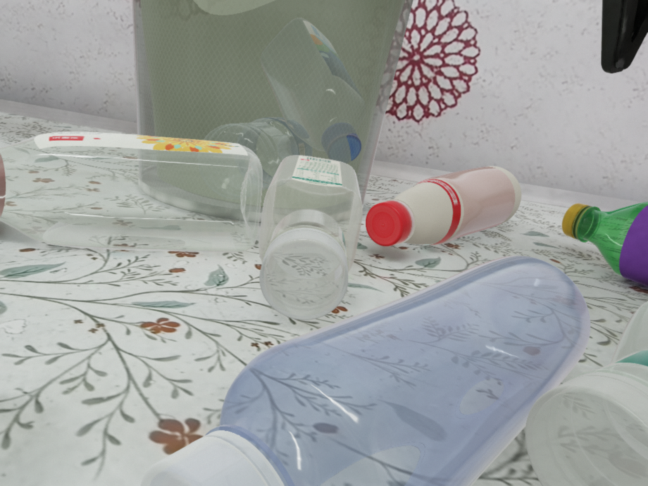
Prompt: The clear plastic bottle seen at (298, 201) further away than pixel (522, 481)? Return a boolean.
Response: true

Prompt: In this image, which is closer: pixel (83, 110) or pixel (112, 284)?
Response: pixel (112, 284)

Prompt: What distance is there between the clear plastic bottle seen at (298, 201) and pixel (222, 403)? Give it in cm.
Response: 12.5 centimeters

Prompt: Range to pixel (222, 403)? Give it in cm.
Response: 18.2 centimeters

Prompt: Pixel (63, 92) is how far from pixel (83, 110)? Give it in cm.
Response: 3.9 centimeters

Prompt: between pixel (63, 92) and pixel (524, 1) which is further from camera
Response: pixel (63, 92)

